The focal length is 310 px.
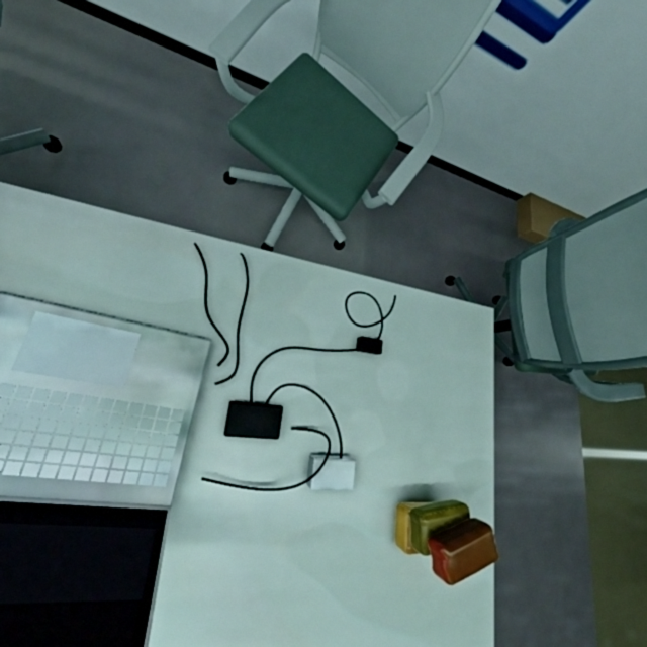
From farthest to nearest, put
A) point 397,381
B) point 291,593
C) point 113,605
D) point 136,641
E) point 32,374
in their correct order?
1. point 397,381
2. point 291,593
3. point 32,374
4. point 113,605
5. point 136,641

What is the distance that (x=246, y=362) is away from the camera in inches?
20.68

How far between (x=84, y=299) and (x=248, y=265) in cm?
25.1

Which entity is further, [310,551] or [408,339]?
[408,339]

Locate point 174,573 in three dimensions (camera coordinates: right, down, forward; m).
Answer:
(-0.213, 0.358, 0.439)

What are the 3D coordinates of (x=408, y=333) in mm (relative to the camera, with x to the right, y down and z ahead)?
(183, 21, 657)

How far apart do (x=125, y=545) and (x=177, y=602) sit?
157 mm

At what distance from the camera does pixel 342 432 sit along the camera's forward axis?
0.565 meters

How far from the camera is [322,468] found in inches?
20.18

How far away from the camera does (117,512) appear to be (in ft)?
1.292

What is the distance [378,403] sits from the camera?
23.70 inches

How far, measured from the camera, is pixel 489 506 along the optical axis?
654mm

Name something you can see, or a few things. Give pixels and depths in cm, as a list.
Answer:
- reddish-brown block (477, 545): 47.8 cm

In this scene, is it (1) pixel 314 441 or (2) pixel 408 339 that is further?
(2) pixel 408 339

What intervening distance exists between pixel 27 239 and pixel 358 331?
0.544 meters

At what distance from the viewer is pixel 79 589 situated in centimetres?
30.5

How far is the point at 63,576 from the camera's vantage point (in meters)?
0.311

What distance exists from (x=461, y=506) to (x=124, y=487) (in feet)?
1.742
